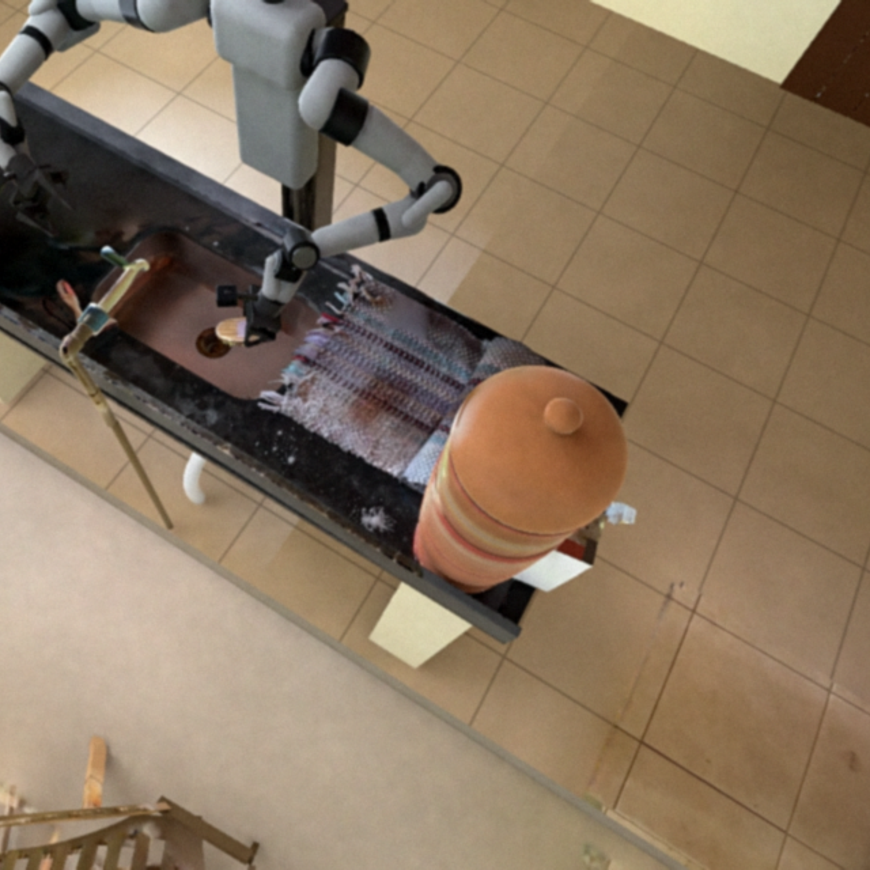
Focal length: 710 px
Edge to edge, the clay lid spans 22.4 centimetres.
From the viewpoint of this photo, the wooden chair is 198.5 centimetres away.
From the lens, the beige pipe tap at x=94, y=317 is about 126.1 centimetres away.
